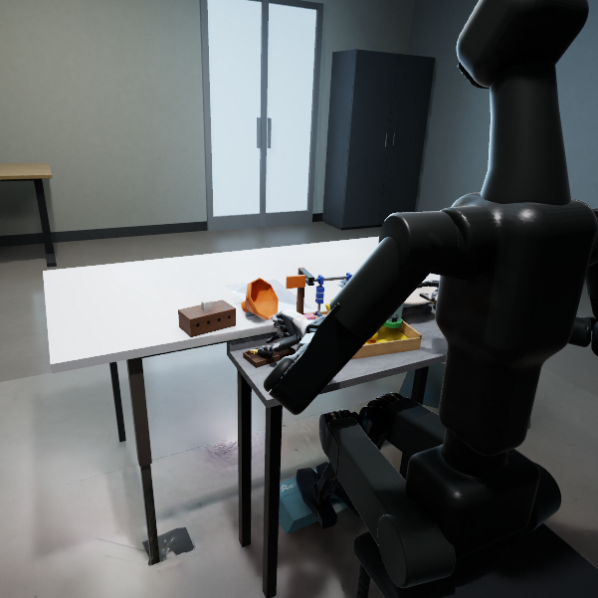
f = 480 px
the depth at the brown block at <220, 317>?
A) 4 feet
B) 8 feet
A)
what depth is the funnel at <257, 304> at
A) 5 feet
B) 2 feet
A)
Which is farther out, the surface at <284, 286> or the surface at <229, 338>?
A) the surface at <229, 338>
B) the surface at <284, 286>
B)
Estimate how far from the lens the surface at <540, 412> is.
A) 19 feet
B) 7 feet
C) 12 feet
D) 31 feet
B)
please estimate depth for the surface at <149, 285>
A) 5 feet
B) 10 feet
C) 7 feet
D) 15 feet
A)
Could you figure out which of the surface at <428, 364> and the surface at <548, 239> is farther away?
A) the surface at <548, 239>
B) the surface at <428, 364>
B)
